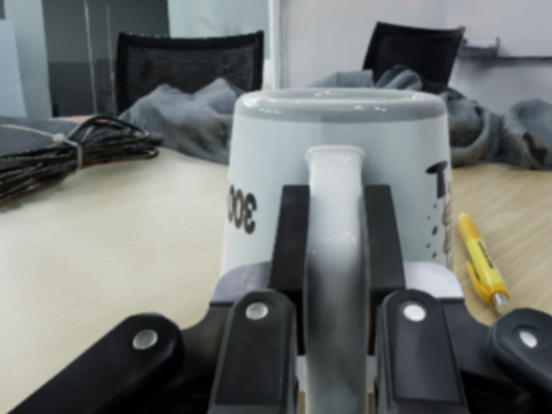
the yellow pen located at 491,284 left-right relation to gripper - right
the black coiled cable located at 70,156 left-right relation to gripper - left
remaining stroke from fingertips to the black coiled cable - 11.4 in
fingertip plane to the yellow pen located at 491,284 - 2.7 in
